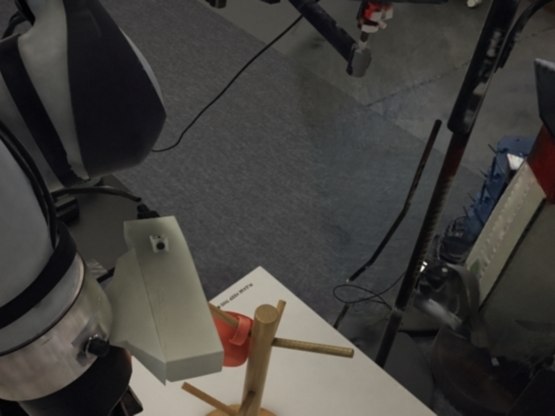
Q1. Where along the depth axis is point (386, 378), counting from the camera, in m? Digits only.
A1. 0.92

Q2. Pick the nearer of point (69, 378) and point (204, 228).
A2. point (69, 378)

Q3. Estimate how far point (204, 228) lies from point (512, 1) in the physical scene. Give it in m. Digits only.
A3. 1.47

